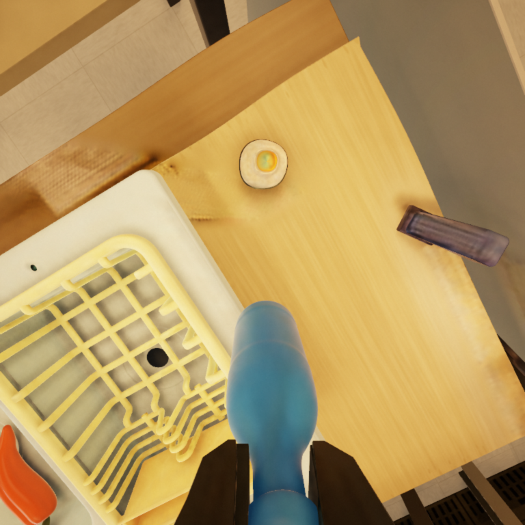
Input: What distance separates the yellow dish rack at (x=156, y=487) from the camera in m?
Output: It's about 0.222 metres away.
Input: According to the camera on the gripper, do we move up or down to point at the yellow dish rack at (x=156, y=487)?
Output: Shift down, then it points at the yellow dish rack at (x=156, y=487).
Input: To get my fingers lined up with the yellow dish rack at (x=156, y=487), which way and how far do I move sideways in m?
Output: 0.078 metres to the left, roughly.
